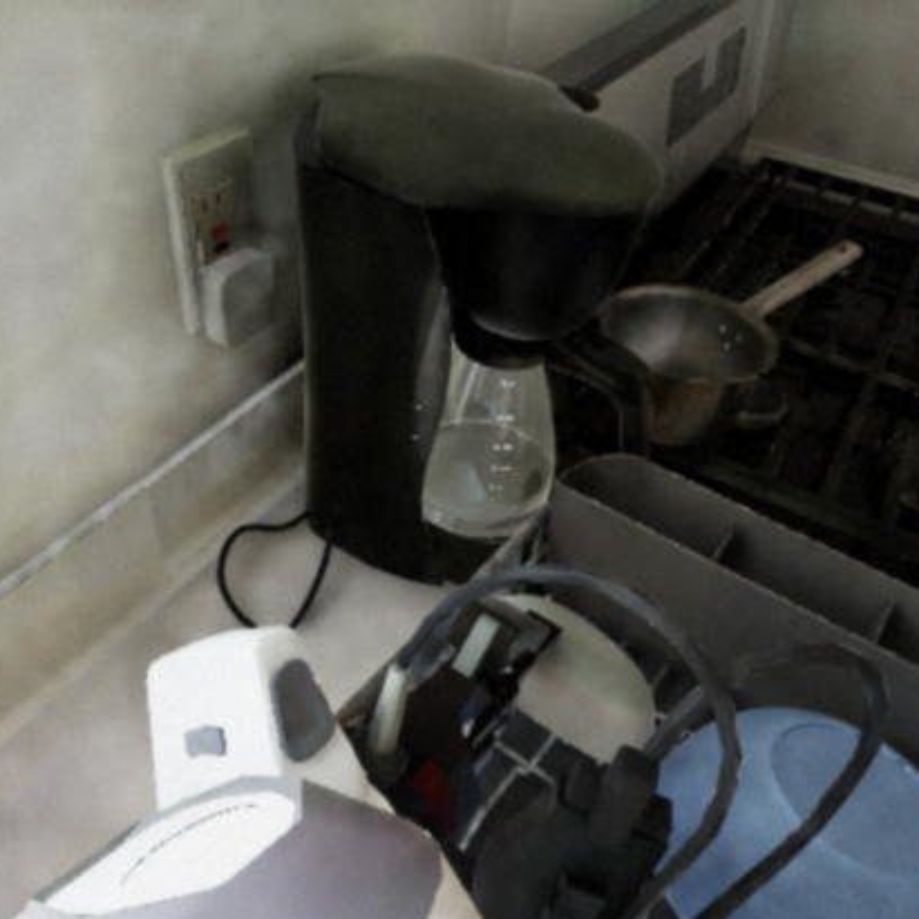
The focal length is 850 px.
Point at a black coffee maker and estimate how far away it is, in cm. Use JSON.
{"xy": [432, 186], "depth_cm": 44.6}
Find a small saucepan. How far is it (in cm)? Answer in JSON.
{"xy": [660, 320], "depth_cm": 80.1}
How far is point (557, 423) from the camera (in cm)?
60.1
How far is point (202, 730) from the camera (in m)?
0.280
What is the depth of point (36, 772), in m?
0.532
